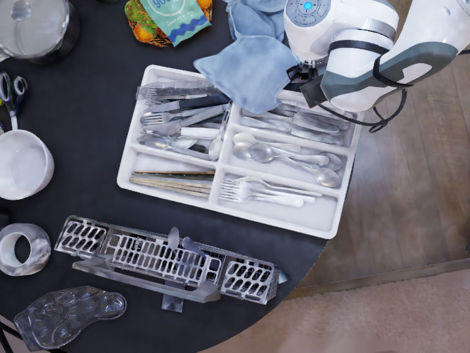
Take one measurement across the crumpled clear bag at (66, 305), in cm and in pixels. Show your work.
Actual size ≈ 10.8 cm
Edge pixels: (58, 290), (80, 331)
Size in the image = sqrt((80 - 58)^2 + (331 - 290)^2) = 47 px
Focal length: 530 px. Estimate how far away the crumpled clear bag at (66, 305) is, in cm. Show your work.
Distance = focal length * actual size / size in the image = 530 * 10.8 / 47 = 121.8 cm
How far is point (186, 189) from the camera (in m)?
1.210
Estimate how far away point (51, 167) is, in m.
1.232
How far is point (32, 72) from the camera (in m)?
1.329
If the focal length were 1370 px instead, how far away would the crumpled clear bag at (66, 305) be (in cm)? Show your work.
Distance = focal length * actual size / size in the image = 1370 * 10.8 / 47 = 314.8 cm
